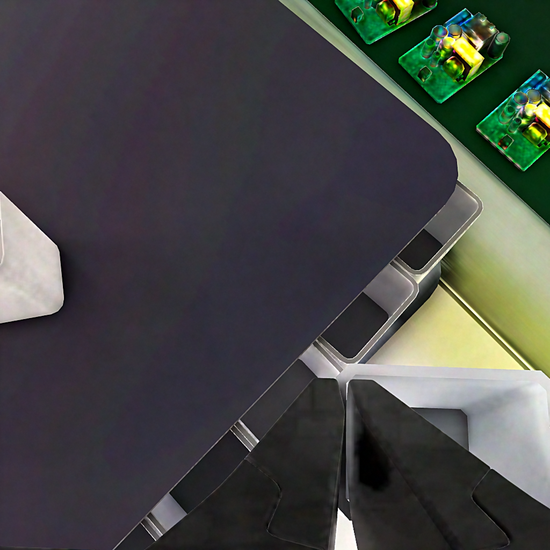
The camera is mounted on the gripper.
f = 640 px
Query: The green circuit board seen at [520, 118] nearer to the lens than the spot at pixel [384, 516]?
A. Yes B. No
Result: B
Query: Estimate depth: the spot at pixel [506, 259].
A. 26.6 centimetres B. 39.7 centimetres
Result: A
Query: From where this photo was taken, how far away is the spot at pixel [289, 96]?
A. 22.2 centimetres B. 34.8 centimetres
Result: A
Query: So how far away from us is the spot at pixel [494, 172] in this picture?
A. 16.6 centimetres B. 29.4 centimetres C. 9.3 centimetres
Result: B
Query: The spot at pixel [504, 340] and the spot at pixel [288, 134]: which is further from the camera?
A. the spot at pixel [504, 340] B. the spot at pixel [288, 134]
Result: A
